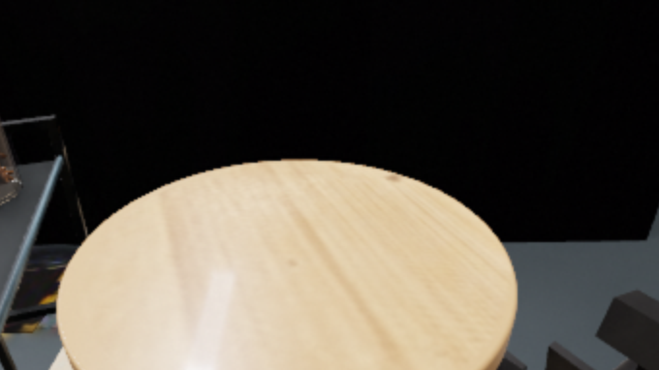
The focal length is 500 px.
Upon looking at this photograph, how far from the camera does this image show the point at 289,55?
1564 millimetres

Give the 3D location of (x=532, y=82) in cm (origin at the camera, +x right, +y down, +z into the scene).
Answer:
(66.9, -34.3, 175.6)

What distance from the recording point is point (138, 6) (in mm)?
1408

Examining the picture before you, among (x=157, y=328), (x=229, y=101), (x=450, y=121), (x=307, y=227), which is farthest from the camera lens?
(x=450, y=121)

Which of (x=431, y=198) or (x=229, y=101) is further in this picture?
(x=229, y=101)

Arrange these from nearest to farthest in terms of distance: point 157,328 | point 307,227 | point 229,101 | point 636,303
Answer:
point 157,328 → point 307,227 → point 636,303 → point 229,101

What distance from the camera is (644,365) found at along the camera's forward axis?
0.254 meters

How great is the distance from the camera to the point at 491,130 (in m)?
1.828

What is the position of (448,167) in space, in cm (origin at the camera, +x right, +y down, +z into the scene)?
(42.9, -6.4, 188.6)

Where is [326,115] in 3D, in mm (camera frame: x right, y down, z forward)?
(-13, -237, 1707)

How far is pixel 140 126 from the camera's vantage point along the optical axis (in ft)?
5.205

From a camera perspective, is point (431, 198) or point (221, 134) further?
point (221, 134)

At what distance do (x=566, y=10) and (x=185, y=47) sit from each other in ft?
3.912

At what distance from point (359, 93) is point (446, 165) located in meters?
0.433

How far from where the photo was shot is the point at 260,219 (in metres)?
0.087

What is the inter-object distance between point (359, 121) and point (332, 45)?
0.289 metres

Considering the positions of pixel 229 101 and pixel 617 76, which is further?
pixel 617 76

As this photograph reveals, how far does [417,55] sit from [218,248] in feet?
5.544

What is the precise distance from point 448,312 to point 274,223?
33mm

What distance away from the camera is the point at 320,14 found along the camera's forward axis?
5.074 ft

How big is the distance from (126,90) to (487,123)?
1.222 metres

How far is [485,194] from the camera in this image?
1950mm

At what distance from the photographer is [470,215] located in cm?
8.8
